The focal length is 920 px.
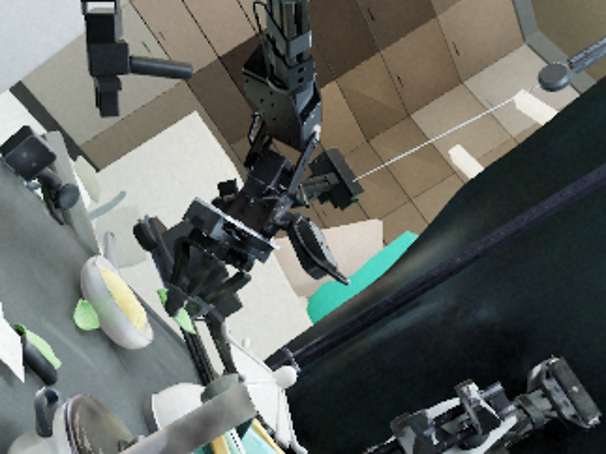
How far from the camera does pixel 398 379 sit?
4.602ft

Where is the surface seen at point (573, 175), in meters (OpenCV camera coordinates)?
(0.437, -0.084, 1.522)

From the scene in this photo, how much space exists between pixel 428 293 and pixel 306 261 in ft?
2.104

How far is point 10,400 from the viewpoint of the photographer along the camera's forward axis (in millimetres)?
687

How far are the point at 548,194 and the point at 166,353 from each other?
691 mm

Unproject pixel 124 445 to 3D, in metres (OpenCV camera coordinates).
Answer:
(-0.123, 0.151, 0.637)

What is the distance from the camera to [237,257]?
37.94 inches

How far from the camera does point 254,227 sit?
0.920 m

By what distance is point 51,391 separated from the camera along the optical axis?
64.3 centimetres

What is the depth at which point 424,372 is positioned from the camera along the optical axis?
54.92 inches

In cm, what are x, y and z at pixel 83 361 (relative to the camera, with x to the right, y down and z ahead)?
(-21.3, 13.0, 88.9)

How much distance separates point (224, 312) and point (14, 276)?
770 millimetres

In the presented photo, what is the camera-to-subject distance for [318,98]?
2.975 feet

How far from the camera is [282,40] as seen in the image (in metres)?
0.783

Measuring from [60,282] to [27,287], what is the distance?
0.343 ft

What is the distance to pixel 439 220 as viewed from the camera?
164.4 centimetres
